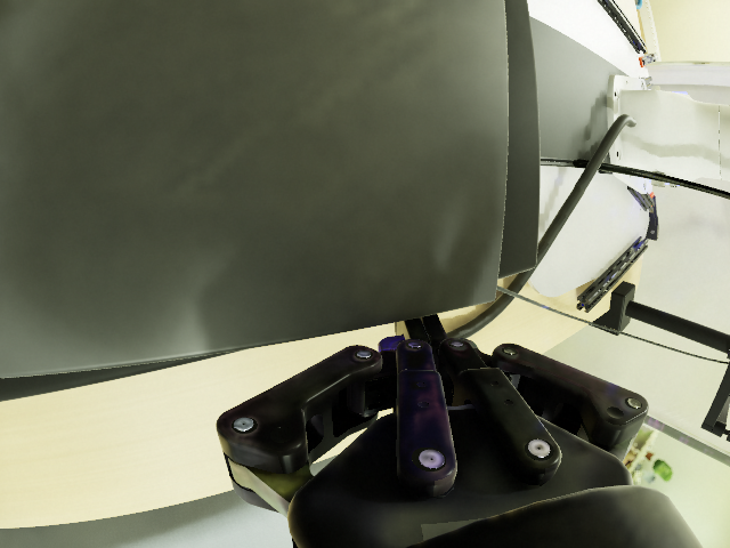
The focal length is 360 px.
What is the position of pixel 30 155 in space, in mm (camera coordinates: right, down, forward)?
(-89, -31, 63)

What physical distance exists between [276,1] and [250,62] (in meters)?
0.02

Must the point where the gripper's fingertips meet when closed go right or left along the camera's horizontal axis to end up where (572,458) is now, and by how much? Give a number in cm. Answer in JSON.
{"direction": "right", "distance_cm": 2.7}

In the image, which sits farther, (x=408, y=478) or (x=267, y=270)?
(x=267, y=270)

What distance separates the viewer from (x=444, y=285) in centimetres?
14.3

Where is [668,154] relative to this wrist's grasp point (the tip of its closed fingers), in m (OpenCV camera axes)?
(0.363, -0.176, 0.156)

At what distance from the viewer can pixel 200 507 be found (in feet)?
2.10

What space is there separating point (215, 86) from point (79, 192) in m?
0.05

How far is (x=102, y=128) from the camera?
0.237 ft

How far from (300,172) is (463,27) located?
0.306 ft

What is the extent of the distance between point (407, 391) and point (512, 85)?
17.3 centimetres

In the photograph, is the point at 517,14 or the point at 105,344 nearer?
the point at 105,344

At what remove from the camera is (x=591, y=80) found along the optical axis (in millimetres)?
322

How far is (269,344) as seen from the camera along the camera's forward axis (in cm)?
11.2

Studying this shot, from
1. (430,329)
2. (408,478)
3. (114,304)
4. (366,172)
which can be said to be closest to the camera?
(408,478)

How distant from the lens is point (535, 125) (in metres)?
0.18

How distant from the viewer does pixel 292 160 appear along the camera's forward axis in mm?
102

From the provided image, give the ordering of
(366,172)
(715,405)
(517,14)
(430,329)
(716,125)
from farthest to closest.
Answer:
(715,405)
(716,125)
(517,14)
(430,329)
(366,172)

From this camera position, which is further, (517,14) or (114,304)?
(517,14)

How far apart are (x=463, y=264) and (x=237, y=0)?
0.419 ft

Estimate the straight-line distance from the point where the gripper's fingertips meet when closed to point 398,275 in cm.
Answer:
4.6

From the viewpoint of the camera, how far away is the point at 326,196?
11.0cm

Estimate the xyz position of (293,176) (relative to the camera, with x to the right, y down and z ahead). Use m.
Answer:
(-0.021, -0.029, 0.103)

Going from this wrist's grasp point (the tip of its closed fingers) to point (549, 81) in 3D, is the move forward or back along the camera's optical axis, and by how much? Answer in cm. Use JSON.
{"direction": "forward", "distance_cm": 11.5}

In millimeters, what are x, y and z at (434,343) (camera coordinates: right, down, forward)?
(26, 26, 131)

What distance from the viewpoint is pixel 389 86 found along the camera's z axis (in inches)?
4.36

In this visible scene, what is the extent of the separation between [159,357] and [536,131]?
0.718ft
